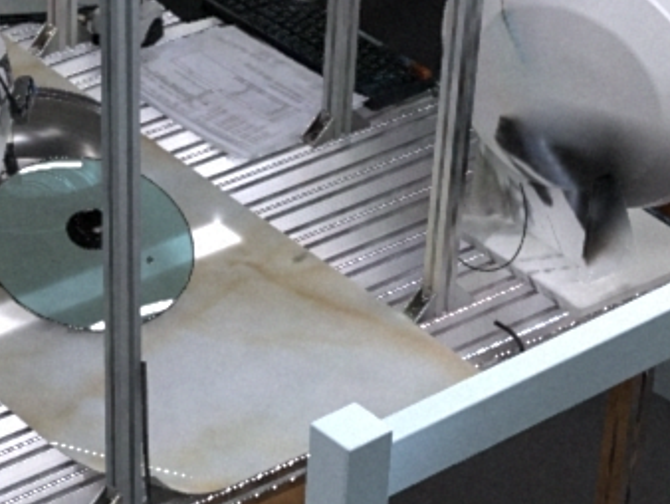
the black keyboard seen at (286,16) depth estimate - 4.47 m
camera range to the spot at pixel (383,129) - 4.27 m
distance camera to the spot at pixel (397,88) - 4.33 m
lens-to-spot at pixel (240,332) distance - 3.84 m
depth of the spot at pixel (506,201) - 4.06 m
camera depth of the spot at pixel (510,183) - 4.04 m
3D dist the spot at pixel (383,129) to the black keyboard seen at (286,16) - 0.29 m
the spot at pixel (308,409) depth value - 3.71 m
